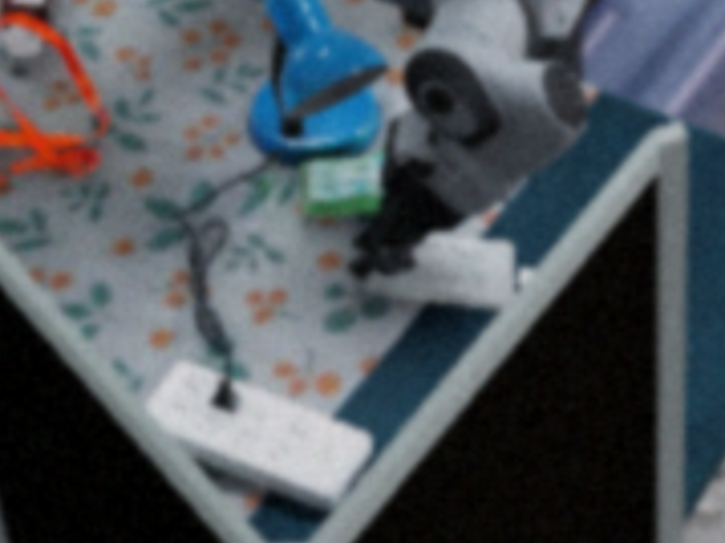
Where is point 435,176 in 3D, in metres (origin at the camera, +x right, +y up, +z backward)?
(0.073, 0.096, -3.503)

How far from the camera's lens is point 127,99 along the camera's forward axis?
3858 millimetres

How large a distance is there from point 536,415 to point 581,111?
0.773 m

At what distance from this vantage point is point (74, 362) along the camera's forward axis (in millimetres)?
2619

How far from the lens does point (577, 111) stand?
3.440m

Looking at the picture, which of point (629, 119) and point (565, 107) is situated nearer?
point (565, 107)

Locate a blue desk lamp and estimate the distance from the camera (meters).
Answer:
(330,119), 3.779 meters

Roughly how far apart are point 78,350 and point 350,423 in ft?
3.134

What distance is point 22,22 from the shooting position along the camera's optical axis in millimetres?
3867

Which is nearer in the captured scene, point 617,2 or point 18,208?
point 18,208

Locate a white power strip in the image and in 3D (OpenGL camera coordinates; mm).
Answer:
[204, 431], at (-159, -161, -3498)

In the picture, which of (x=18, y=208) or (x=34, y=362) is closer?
(x=34, y=362)

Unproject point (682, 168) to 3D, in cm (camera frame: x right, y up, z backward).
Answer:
(25.2, 8.1, -273.8)

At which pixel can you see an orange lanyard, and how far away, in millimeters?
[2,135], 3823 millimeters

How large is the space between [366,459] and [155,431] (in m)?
0.956

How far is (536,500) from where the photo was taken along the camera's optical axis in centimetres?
280.2

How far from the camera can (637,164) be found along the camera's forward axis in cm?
269.7

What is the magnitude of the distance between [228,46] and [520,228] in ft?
1.418

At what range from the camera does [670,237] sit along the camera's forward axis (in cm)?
279.3

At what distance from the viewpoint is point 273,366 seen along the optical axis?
3.590m
